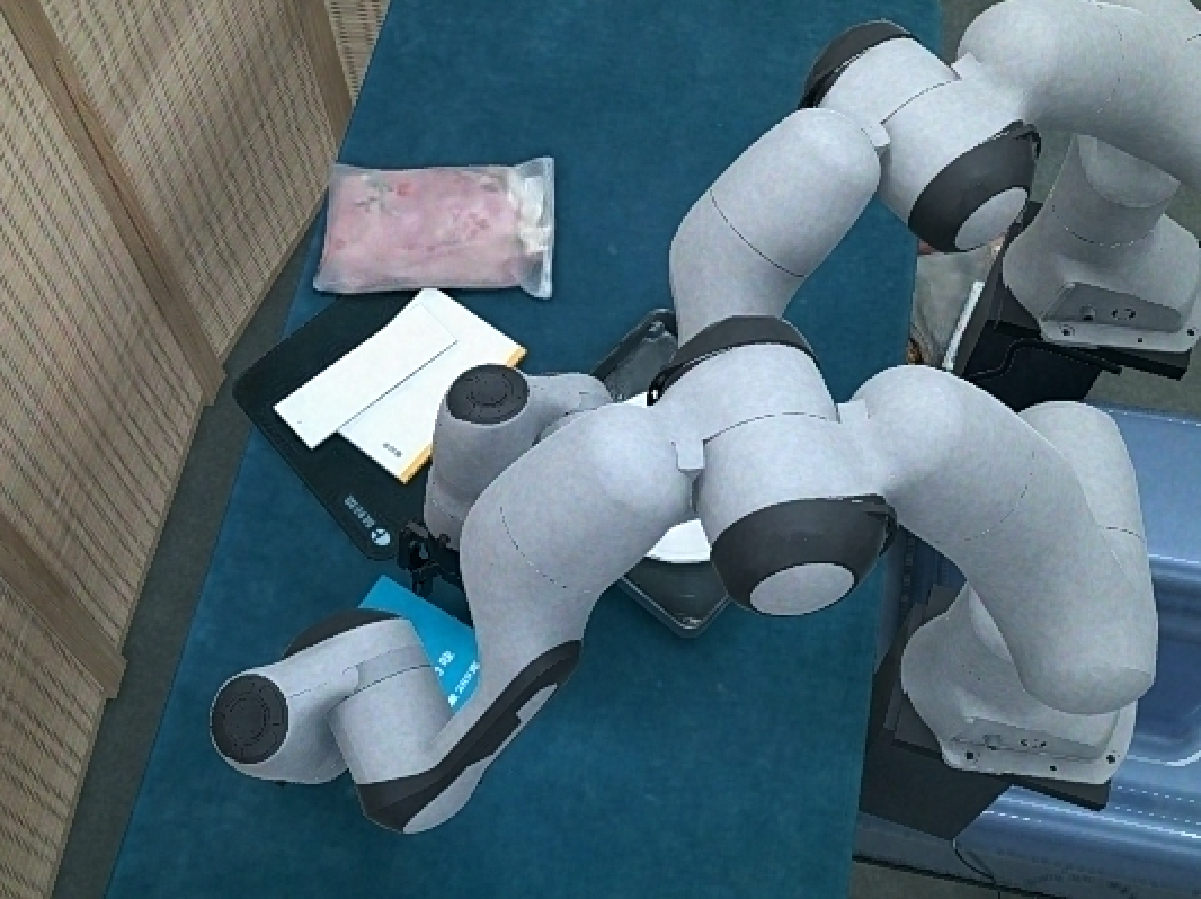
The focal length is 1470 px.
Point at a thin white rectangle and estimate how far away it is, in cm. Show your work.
Location: (359, 390)
Opposite edges: (292, 428), (439, 320)
Size in the image = √((439 - 292)² + (428 - 320)²) = 182 px
Real size ≈ 21.0 cm
Depth = focal length × real size / size in the image = 1470 × 21.0 / 182 = 169.6 cm
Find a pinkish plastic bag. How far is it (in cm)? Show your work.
Location: (406, 210)
Opposite edges: (326, 221), (554, 228)
Size in the image = √((554 - 326)² + (228 - 221)²) = 228 px
Real size ≈ 27.4 cm
Depth = focal length × real size / size in the image = 1470 × 27.4 / 228 = 176.7 cm
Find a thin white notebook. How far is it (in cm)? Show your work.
Location: (406, 424)
Opposite edges: (356, 448), (477, 317)
Size in the image = √((477 - 356)² + (448 - 317)²) = 178 px
Real size ≈ 21.1 cm
Depth = focal length × real size / size in the image = 1470 × 21.1 / 178 = 174.3 cm
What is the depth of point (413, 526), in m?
1.464
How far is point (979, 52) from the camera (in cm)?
118.5
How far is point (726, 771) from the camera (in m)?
1.461
